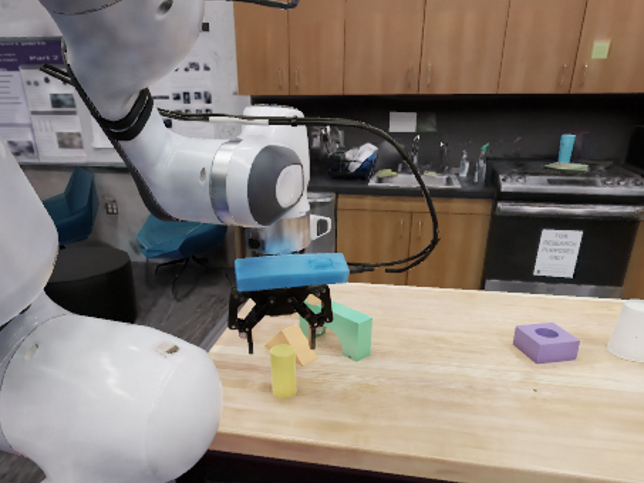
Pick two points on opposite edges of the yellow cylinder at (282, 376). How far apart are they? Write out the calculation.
Real size ≈ 8.6 cm
Endpoints: (282, 343), (282, 399)
Size in the image = 399 - 343 = 56 px
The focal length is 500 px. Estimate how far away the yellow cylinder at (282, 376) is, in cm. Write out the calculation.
Depth = focal length · real size / size in the image = 500 · 8.6 / 56 = 76.8 cm
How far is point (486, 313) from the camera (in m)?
1.05
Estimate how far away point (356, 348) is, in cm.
86.7
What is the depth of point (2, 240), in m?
0.26
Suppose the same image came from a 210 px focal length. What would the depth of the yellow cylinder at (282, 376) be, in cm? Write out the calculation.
Depth = focal length · real size / size in the image = 210 · 8.6 / 56 = 32.2 cm
